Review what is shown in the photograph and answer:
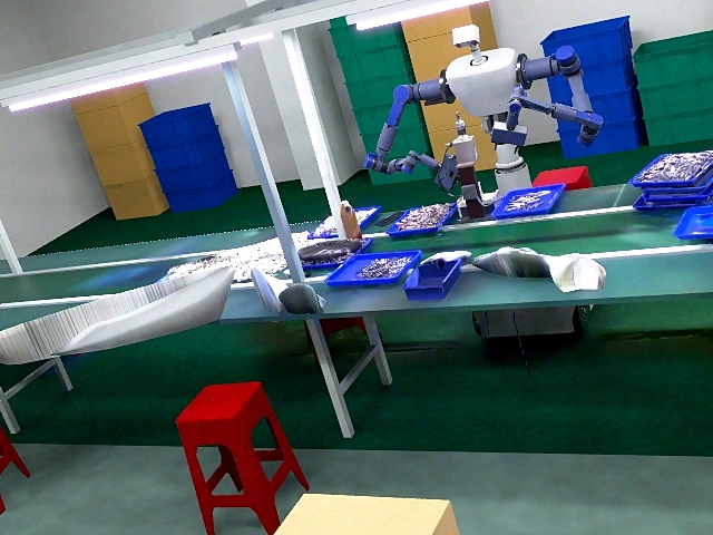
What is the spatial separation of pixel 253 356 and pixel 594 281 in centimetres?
271.3

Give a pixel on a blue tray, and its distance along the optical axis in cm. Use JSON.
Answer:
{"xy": [546, 198], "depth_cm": 410.9}

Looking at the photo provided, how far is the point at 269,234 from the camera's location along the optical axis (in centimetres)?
480.6

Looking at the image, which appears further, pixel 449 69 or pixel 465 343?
pixel 465 343

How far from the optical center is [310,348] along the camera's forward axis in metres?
5.278

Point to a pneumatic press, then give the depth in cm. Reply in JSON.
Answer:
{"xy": [468, 183], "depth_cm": 408.8}

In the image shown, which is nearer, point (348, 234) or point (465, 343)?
point (348, 234)

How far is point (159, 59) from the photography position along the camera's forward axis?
140.22 inches

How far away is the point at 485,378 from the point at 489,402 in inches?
9.25

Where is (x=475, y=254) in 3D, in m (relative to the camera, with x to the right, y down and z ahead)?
(0.477, -0.052, 3.731)

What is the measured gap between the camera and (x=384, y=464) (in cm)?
395.1

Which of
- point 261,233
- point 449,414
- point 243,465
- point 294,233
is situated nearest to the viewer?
point 243,465

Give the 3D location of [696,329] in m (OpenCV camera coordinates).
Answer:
(1.570, 0.285, 4.279)

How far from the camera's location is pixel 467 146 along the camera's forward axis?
159.69 inches

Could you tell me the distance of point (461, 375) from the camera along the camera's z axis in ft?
14.743

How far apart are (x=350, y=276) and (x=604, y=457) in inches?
48.53

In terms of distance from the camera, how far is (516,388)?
4234 millimetres

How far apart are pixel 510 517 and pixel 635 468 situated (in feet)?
1.665

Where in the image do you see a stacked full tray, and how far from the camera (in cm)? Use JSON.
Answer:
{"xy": [638, 184], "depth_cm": 362.1}

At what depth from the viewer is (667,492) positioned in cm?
328.2
